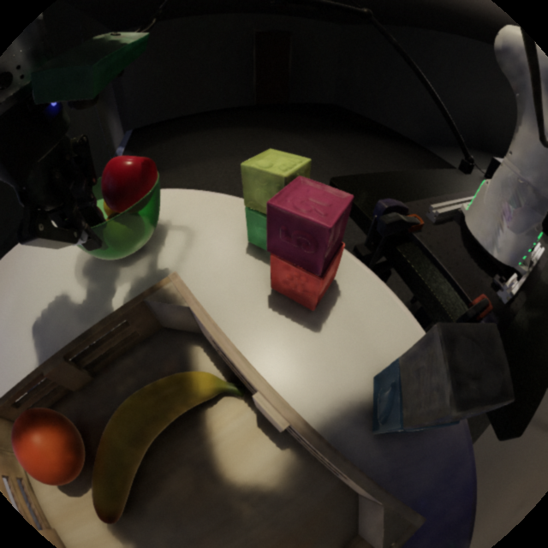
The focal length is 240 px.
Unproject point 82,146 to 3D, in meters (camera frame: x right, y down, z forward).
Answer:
(-0.189, -0.126, 0.161)

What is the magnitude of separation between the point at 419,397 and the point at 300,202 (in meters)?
0.162

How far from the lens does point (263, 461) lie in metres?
0.147

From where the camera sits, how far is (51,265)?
0.905ft

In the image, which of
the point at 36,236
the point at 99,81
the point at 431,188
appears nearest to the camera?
the point at 99,81

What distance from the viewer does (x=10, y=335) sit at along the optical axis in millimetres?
190

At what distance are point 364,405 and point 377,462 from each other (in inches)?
2.16

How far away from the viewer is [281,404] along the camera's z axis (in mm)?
135

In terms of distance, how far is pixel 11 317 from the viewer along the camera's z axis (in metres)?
0.208

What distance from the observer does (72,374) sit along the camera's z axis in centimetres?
15.2

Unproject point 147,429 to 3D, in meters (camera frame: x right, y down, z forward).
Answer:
(-0.091, 0.112, 0.132)

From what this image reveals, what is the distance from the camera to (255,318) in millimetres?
234

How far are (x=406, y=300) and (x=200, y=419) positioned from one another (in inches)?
65.71

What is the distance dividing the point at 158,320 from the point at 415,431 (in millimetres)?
261

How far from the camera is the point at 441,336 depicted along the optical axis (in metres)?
0.105

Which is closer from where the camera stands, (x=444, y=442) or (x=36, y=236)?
(x=36, y=236)

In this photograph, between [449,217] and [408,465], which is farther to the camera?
[449,217]
